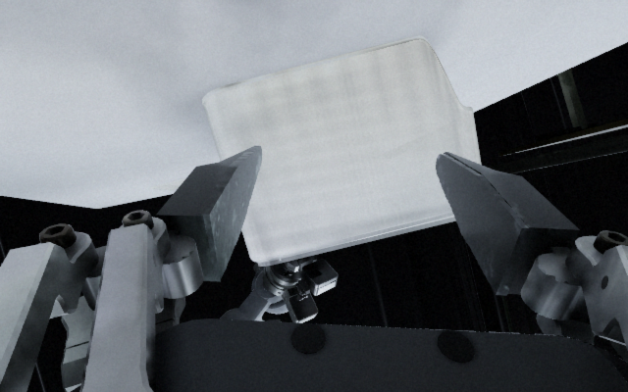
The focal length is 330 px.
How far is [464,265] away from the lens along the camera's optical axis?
1.430 meters

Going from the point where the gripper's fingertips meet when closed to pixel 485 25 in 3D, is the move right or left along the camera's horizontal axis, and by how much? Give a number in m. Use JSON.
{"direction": "right", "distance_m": 0.073}

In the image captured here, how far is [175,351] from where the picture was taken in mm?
41

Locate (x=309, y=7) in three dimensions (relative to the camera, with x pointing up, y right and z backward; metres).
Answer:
(0.067, -0.002, -0.118)

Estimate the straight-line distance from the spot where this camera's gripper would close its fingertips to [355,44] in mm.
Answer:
59

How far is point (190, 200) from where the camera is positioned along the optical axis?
0.081 m

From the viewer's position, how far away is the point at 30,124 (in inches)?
6.36

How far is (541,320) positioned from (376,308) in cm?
165.4

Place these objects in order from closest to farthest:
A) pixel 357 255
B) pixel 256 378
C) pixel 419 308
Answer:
pixel 256 378, pixel 357 255, pixel 419 308

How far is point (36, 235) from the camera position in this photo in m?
1.392

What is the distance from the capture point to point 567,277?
0.215 feet

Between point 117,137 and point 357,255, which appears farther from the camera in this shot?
point 357,255

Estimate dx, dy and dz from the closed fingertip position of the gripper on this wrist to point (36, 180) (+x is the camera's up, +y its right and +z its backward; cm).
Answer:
(-0.4, -23.5, -13.4)

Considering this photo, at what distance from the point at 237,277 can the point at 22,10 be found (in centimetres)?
144.4

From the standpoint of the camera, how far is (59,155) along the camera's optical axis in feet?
0.711

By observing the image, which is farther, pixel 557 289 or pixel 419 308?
pixel 419 308

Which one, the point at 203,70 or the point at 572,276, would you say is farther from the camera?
the point at 203,70

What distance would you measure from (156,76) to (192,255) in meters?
0.105

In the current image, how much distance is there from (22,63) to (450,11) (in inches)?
6.50

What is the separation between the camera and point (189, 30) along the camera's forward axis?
116 mm

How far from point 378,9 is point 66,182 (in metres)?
0.302

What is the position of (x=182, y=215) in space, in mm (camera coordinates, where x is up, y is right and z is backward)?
(-4, -30, -75)

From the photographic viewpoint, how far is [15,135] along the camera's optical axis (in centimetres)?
17.0

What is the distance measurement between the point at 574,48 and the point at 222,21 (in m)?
0.259

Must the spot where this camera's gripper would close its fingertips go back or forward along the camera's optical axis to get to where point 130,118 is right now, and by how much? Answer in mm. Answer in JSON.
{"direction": "forward", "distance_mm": 50}

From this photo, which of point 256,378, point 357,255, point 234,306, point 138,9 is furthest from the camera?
point 357,255

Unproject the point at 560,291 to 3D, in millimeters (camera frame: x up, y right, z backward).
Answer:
(-19, 49, -66)
